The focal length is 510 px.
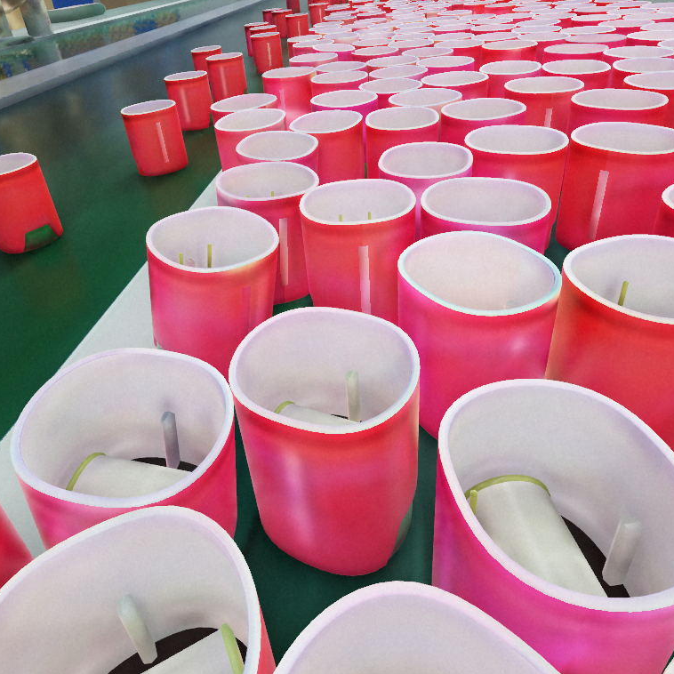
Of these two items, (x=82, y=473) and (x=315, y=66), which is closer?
(x=82, y=473)

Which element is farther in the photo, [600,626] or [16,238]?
[16,238]

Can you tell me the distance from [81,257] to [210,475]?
0.549 ft

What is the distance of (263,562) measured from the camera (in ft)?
0.321

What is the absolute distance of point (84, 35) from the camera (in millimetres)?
1012

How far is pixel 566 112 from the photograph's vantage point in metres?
0.201

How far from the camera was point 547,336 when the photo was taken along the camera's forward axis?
100 millimetres

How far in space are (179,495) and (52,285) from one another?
0.505 feet

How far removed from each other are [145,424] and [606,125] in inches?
6.42

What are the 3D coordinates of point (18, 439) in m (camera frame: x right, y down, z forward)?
(-0.043, 0.013, 0.069)

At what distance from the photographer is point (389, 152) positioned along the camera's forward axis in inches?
6.17

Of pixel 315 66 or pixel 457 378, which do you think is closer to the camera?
pixel 457 378

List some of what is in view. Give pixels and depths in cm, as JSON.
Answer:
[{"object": "red case", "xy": [31, 207], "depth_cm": 20.0}]

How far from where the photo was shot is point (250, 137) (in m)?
0.172

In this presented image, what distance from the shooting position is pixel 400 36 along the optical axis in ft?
1.141

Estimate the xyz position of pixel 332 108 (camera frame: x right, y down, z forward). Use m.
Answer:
(-0.002, -0.098, 0.205)

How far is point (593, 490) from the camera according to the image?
0.276ft
